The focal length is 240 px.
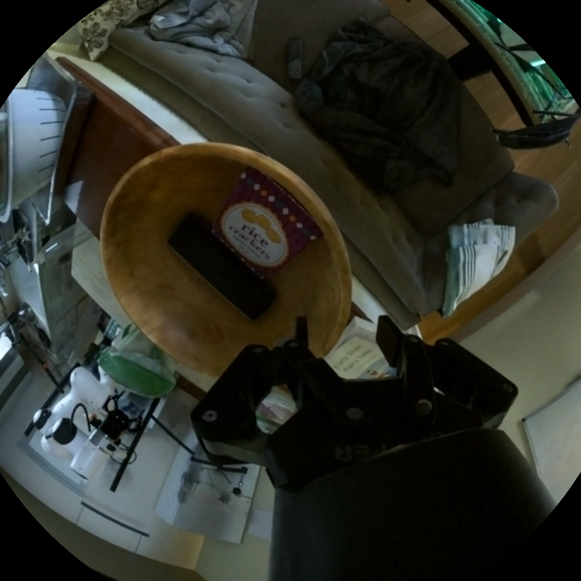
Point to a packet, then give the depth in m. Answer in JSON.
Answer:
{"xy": [254, 217], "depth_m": 0.203}

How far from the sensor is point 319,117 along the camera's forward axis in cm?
59.3

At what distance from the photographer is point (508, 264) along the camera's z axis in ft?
4.012

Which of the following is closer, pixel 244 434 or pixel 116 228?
pixel 244 434

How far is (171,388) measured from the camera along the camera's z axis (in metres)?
0.532

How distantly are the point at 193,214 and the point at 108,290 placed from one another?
0.684 meters

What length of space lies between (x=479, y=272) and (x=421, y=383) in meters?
0.769

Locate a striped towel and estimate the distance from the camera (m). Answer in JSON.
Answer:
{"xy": [468, 252], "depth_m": 0.603}

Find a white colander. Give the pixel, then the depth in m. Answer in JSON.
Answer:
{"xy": [50, 171], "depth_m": 0.221}

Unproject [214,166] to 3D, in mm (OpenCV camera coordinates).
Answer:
(-77, -126, 209)

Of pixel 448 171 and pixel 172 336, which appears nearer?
pixel 172 336

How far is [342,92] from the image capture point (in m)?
0.584

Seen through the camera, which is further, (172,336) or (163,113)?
(163,113)

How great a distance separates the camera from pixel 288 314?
1.036 ft

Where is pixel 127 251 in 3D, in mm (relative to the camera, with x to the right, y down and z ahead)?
(-204, -49, 244)

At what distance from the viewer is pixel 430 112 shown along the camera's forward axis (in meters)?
0.512

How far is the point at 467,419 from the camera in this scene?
61 millimetres

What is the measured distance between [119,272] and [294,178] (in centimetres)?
23.9

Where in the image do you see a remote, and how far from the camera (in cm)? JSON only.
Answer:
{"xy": [294, 58], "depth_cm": 54.4}

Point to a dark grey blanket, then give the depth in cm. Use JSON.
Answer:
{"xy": [373, 89], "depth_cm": 53.0}

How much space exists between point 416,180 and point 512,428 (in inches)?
58.14

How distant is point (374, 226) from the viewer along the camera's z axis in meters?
0.628
